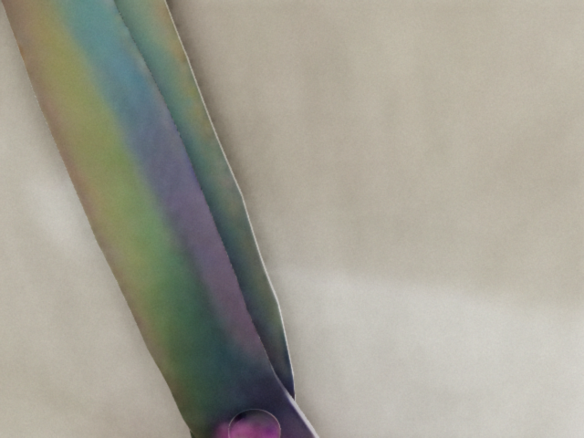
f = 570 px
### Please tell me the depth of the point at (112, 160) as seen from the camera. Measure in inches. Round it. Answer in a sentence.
The distance between the camera and the point at (112, 160) comes out to 3 inches.

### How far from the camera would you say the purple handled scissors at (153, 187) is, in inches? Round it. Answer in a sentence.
The purple handled scissors at (153, 187) lie at roughly 3 inches from the camera.

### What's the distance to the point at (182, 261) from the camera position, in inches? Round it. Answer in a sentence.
The point at (182, 261) lies at roughly 3 inches from the camera.

